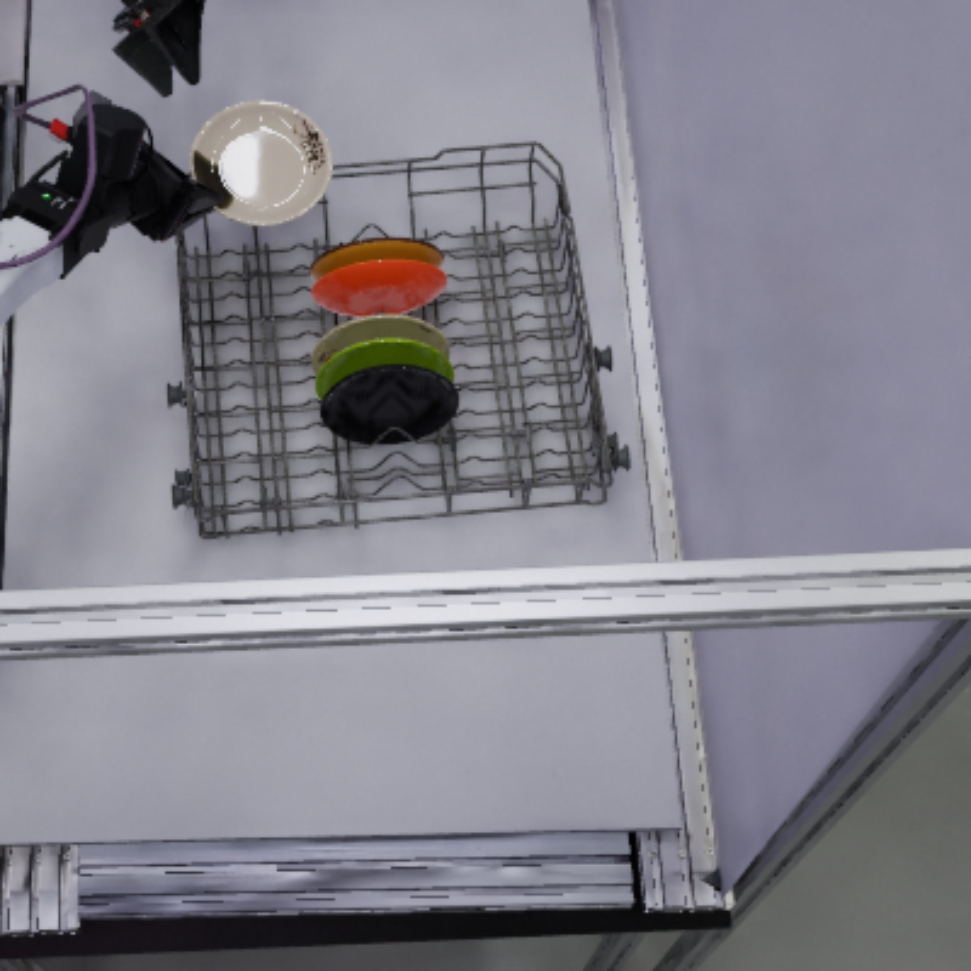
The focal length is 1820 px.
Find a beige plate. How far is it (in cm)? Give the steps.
Location: (273, 185)
Edge pixels: (189, 162), (332, 162)
Apparent span = 332 - 189 = 143 px
Real span ≈ 15.3 cm
Distance = focal length · real span / apparent span = 1820 · 15.3 / 143 = 194.7 cm
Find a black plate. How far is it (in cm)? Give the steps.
Location: (382, 399)
Edge pixels: (320, 404), (458, 404)
Apparent span = 458 - 320 = 138 px
Real span ≈ 15.1 cm
Distance = focal length · real span / apparent span = 1820 · 15.1 / 138 = 199.1 cm
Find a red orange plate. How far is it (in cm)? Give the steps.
Location: (379, 287)
Edge pixels: (311, 292), (446, 283)
Apparent span = √((446 - 311)² + (292 - 283)²) = 135 px
Real span ≈ 15.0 cm
Distance = focal length · real span / apparent span = 1820 · 15.0 / 135 = 202.2 cm
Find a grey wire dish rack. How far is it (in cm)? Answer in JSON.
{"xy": [591, 367], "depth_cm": 196.3}
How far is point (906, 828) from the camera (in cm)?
261.1
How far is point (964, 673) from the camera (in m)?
1.209
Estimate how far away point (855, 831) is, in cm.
261.1
